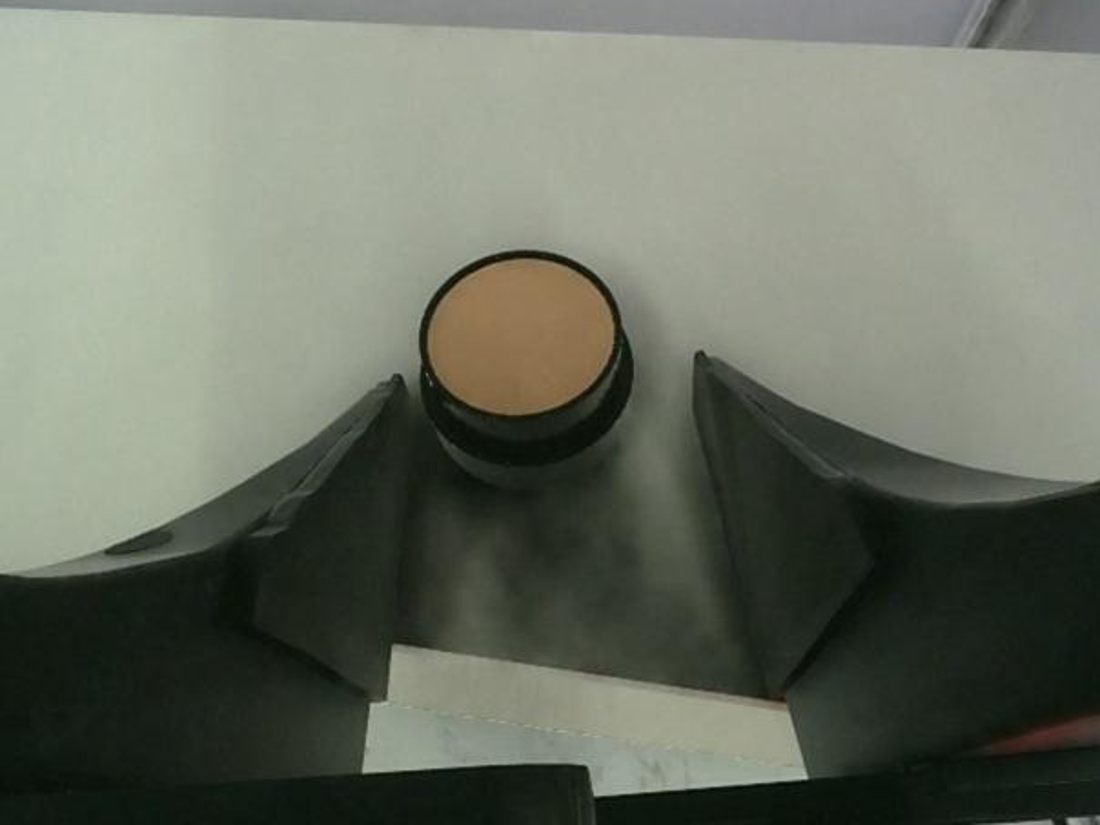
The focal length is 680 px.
Width across the small jar, please. Give it in centimetres. Just the number.
4.5

depth of the small jar
Give it in centimetres. Just the number.
12.5

